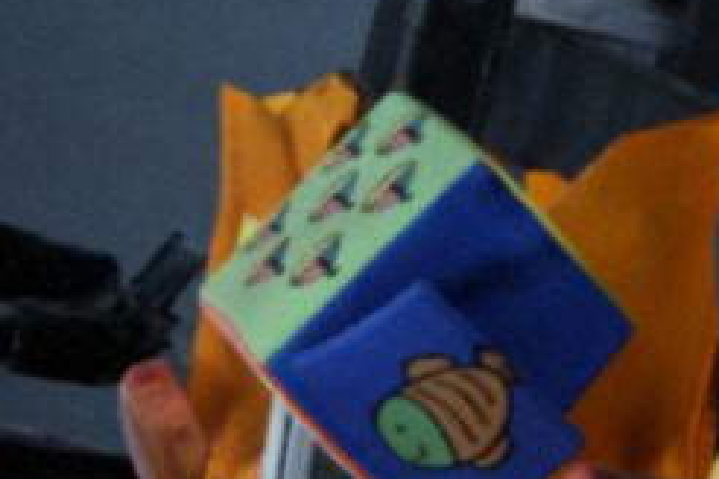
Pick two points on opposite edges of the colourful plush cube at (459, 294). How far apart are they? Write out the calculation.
Actual size ≈ 8.1 cm
Endpoints: (315, 439), (541, 213)
Apparent size = √((541 − 315)² + (439 − 213)²) = 320 px
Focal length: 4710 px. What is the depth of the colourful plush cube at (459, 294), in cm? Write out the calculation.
Depth = focal length × actual size / apparent size = 4710 × 8.1 / 320 = 119.2 cm
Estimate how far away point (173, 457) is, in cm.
151.0
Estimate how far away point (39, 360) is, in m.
1.573
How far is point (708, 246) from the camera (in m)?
1.208
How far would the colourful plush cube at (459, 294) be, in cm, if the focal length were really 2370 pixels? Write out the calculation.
Depth = focal length × actual size / apparent size = 2370 × 8.1 / 320 = 60.0 cm
